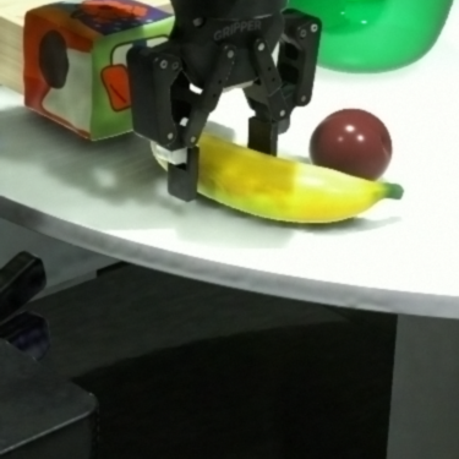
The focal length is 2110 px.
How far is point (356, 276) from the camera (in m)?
1.257
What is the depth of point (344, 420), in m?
2.573
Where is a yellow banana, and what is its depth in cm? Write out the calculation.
Pixel: (283, 197)
Edge pixels: (286, 221), (302, 162)
Size in the image = sqrt((302 - 286)^2 + (221 - 162)^2) = 61 px
Physical size: about 3.7 cm
Depth = focal length * physical size / size in the image = 2110 * 3.7 / 61 = 128.0 cm
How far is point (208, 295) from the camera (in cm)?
286.6
